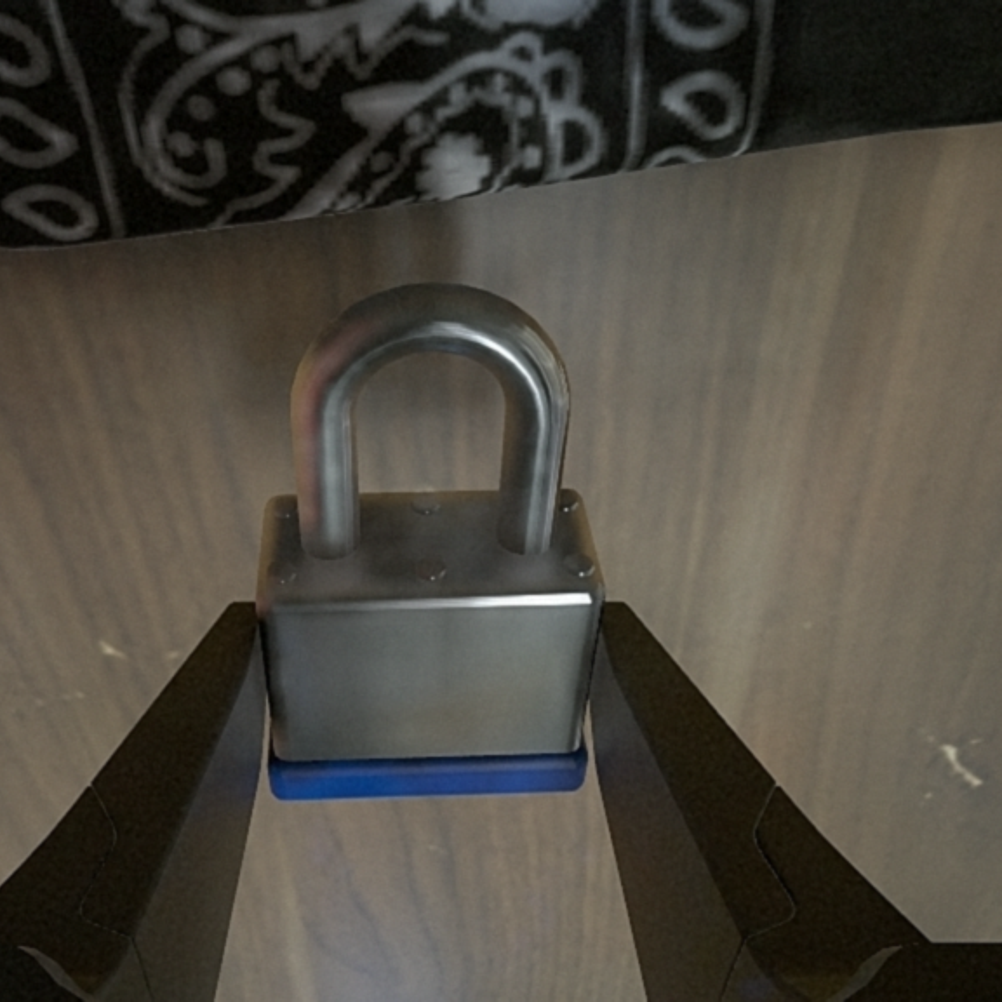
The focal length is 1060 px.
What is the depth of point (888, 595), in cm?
21.0
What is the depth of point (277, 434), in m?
0.18
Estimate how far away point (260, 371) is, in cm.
17.1
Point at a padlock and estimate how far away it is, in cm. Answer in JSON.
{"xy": [505, 594], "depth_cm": 11.8}
